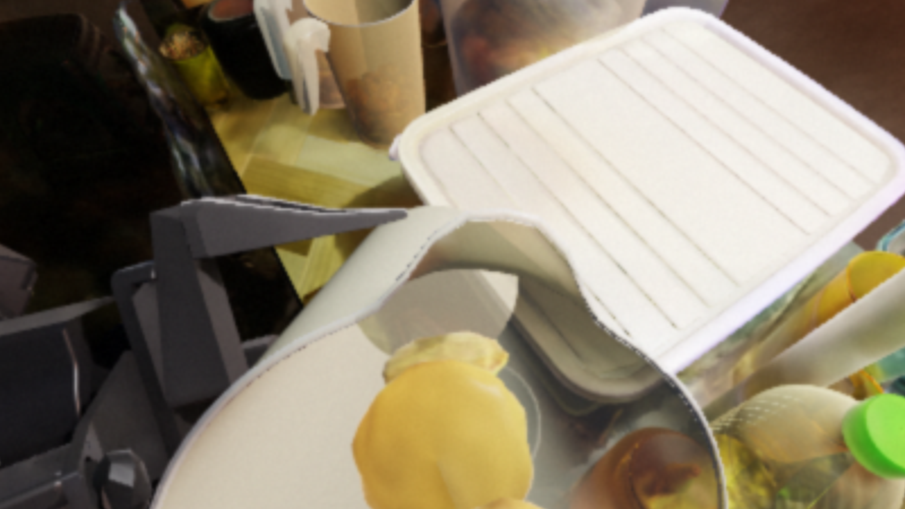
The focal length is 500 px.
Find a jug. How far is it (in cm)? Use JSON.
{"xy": [376, 71], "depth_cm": 49.3}
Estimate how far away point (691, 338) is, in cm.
32.7
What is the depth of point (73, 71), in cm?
142.1
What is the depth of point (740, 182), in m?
0.411
